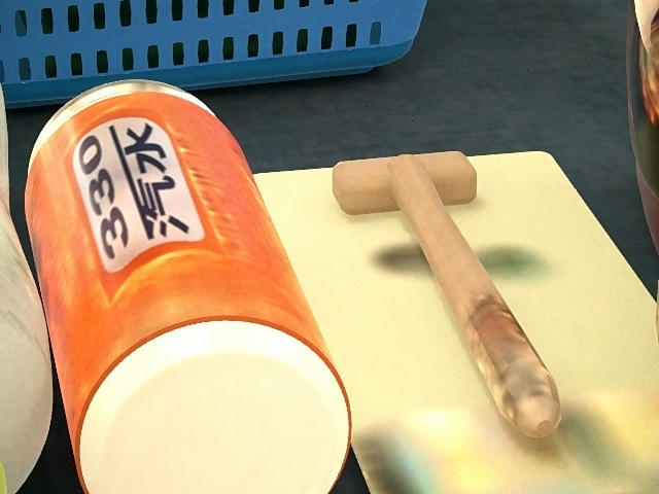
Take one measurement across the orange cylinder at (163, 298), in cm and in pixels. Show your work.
Actual size ≈ 5.4 cm
Endpoints: (47, 322), (294, 272)
Size in the image = sqrt((294 - 47)^2 + (322 - 272)^2) = 252 px
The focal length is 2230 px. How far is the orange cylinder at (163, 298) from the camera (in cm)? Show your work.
Distance from the camera = focal length * actual size / size in the image = 2230 * 5.4 / 252 = 47.8 cm
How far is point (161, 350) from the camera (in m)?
0.430
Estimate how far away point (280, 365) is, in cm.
43.4
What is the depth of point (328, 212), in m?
0.603
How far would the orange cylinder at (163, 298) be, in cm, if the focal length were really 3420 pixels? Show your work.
Distance from the camera = focal length * actual size / size in the image = 3420 * 5.4 / 252 = 73.3 cm
